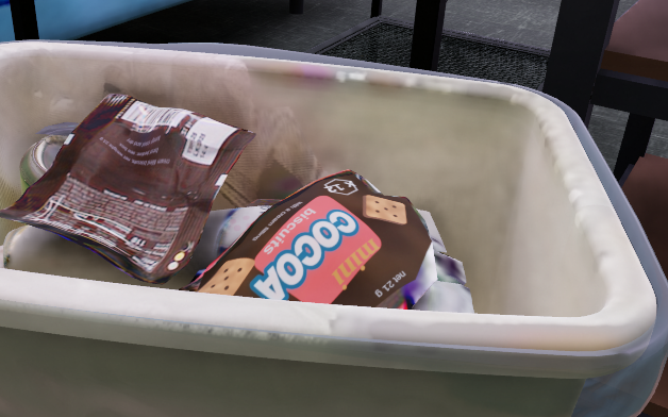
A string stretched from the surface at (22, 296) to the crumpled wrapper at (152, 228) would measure 14cm.
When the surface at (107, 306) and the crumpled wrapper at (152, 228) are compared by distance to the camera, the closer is the surface at (107, 306).
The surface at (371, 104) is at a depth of 40cm.
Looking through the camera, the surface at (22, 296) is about 21cm away.
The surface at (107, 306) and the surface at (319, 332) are 6cm apart.
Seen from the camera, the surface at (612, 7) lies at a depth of 42cm.
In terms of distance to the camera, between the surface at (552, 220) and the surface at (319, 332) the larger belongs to the surface at (552, 220).
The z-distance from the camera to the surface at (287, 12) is 188cm.
